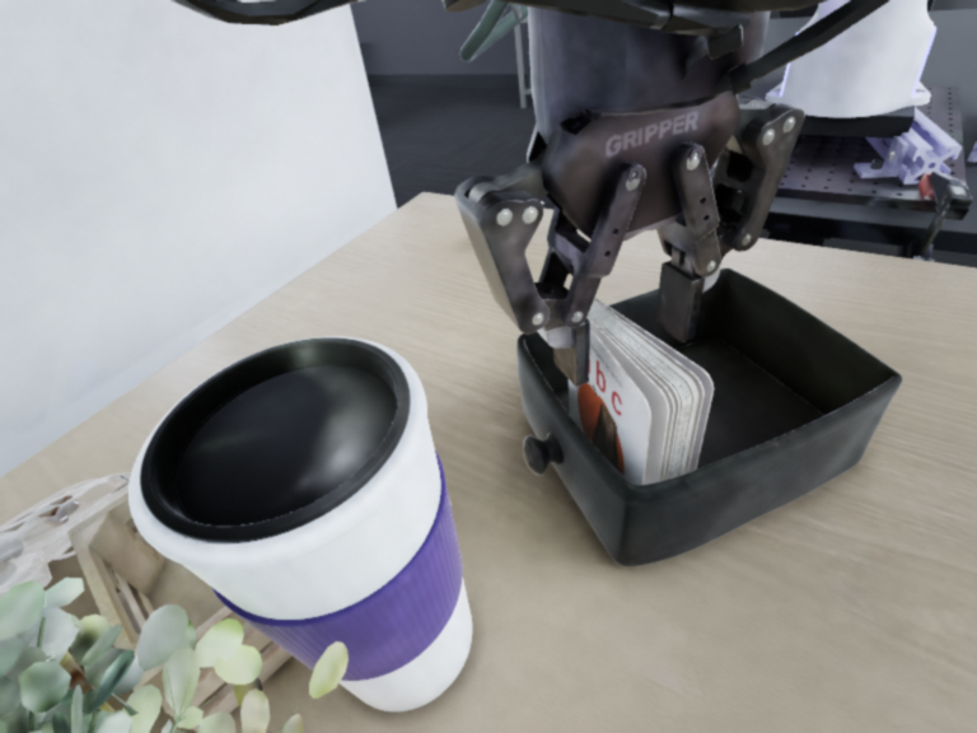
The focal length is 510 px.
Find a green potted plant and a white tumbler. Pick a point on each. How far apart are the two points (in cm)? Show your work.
Green potted plant: pixel (38, 633), depth: about 12.9 cm
White tumbler: pixel (406, 615), depth: about 17.4 cm
Difference across the image: about 8.7 cm
Depth difference = 17.4 - 12.9 = 4.5 cm
Straight-line distance = sqrt(difference across the image^2 + depth difference^2) = sqrt(8.7^2 + 4.5^2) = 9.8 cm
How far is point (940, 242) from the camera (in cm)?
57.9
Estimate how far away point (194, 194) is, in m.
0.527
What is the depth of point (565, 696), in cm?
23.4
